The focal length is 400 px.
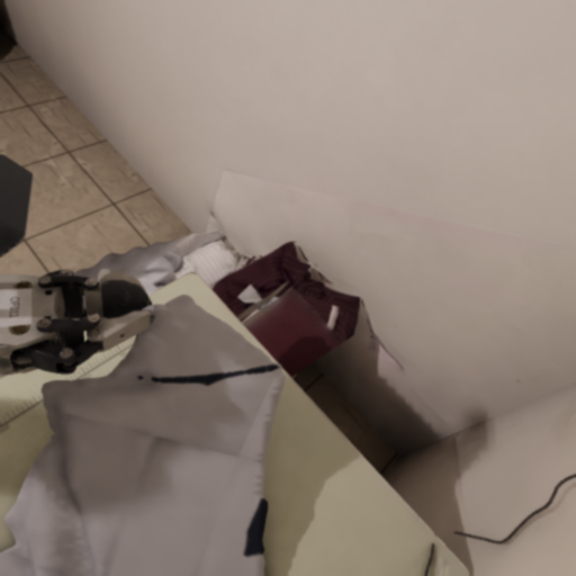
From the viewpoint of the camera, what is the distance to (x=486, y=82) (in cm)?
58.0

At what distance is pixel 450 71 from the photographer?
1.994ft

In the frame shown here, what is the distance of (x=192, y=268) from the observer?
4.131 feet

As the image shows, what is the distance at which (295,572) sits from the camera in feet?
1.483

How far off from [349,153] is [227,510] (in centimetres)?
68.3

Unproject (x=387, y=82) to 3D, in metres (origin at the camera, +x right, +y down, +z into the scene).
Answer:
(0.173, -0.356, 0.690)

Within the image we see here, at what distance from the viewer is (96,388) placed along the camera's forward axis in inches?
15.16

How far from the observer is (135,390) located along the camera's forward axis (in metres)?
0.388

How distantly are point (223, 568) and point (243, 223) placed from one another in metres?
0.997

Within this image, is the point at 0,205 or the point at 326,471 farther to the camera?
the point at 326,471

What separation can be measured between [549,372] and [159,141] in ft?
4.420

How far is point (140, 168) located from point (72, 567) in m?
1.535

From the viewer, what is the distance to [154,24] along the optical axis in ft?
3.583

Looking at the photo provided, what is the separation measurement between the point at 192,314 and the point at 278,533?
0.970 feet

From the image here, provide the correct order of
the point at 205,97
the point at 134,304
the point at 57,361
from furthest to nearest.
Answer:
the point at 205,97
the point at 134,304
the point at 57,361

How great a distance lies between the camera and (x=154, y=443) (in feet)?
1.343

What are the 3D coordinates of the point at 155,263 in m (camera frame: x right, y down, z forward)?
(-0.415, -0.076, 1.249)

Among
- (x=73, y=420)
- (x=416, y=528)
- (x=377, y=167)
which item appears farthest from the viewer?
(x=377, y=167)

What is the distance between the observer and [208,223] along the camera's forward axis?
145.4 cm

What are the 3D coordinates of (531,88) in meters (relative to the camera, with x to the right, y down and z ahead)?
(0.333, -0.273, 0.544)

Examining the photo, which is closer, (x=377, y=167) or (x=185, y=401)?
(x=185, y=401)

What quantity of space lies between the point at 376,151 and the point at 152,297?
503mm

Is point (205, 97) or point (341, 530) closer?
point (341, 530)
